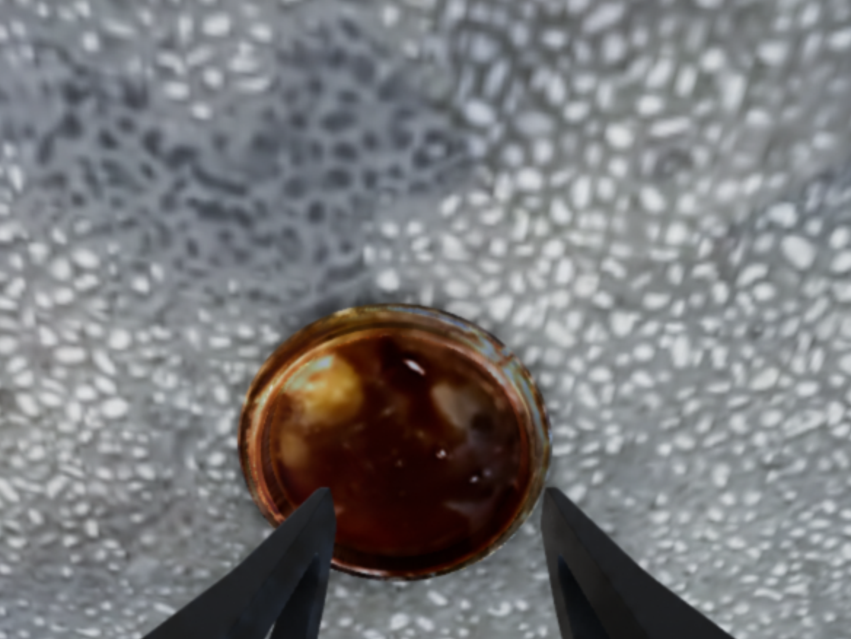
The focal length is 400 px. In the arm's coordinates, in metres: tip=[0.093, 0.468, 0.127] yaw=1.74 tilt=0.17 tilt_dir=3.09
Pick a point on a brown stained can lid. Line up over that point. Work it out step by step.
Brown stained can lid: pixel (381, 436)
Spot straight below the gripper: (433, 436)
Gap right in the picture: about -0.018 m
Gap up in the picture: about 0.000 m
Picture right, in the arm's axes = (cos(yaw), sin(yaw)) = (cos(1.74), sin(1.74)) = (-0.168, 0.986)
Picture up, in the arm's axes = (-sin(yaw), cos(yaw)) = (-0.986, -0.168)
Move = gap right * picture right + gap up * picture up = -0.018 * (-0.168, 0.986) + 0.000 * (-0.986, -0.168) = (0.003, -0.018) m
Goal = tip + move = (0.093, 0.468) + (0.003, -0.018) = (0.096, 0.450) m
Distance to move = sqrt(0.003^2 + (-0.018)^2) = 0.018 m
Already lined up (within 0.02 m)? 0.018 < 0.02, so yes
